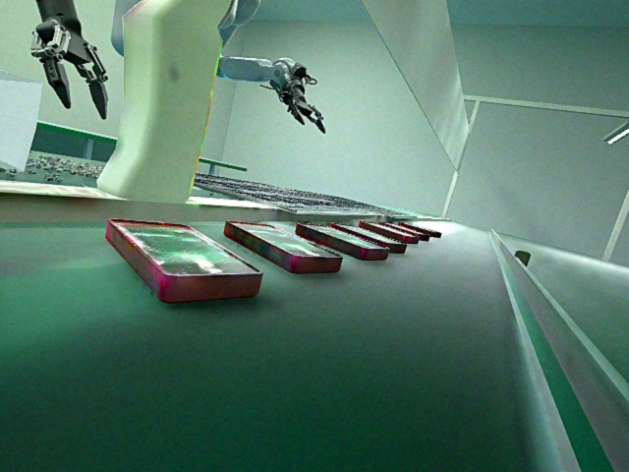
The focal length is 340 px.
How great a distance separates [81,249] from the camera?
220 millimetres

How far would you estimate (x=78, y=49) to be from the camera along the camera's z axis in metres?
0.531

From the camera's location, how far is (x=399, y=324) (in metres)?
0.225

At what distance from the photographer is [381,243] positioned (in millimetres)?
488

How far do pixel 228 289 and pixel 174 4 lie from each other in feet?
0.867

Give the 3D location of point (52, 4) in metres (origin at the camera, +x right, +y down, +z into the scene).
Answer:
(-0.379, -0.335, 0.498)

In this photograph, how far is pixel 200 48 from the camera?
1.079 ft

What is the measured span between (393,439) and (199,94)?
34.1cm

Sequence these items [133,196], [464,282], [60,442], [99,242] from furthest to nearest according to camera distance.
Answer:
1. [464,282]
2. [133,196]
3. [99,242]
4. [60,442]

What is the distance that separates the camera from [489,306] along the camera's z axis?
33.2cm

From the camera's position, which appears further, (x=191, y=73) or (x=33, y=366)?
(x=191, y=73)

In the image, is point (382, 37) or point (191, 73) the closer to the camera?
point (191, 73)

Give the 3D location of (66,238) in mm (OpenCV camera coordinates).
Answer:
(-168, 2, 233)

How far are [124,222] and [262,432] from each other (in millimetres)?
204

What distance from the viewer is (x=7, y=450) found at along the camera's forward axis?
0.263ft

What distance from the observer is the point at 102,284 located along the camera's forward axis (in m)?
0.177

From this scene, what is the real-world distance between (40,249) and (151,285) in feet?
0.281
